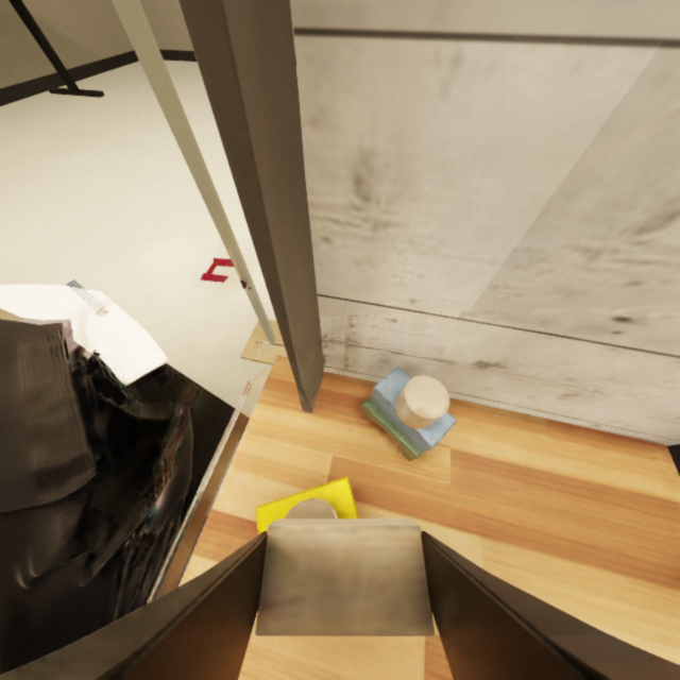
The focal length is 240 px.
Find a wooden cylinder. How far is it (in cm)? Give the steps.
Location: (417, 393)
Edges: (402, 421), (440, 383)
Apparent size = sqrt((440 - 402)^2 + (421 - 383)^2) = 54 px
Actual size: about 3.8 cm
Depth = focal length * actual size / apparent size = 240 * 3.8 / 54 = 16.9 cm
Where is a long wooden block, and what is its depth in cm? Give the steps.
Location: (322, 599)
Edges: (262, 577), (425, 577)
Apparent size = 425 - 262 = 163 px
Actual size: about 5.8 cm
Depth = focal length * actual size / apparent size = 240 * 5.8 / 163 = 8.5 cm
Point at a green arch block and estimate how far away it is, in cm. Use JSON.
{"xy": [374, 415], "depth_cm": 20.6}
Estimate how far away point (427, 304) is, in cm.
14.2
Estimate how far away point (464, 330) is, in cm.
15.4
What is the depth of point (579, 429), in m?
0.227
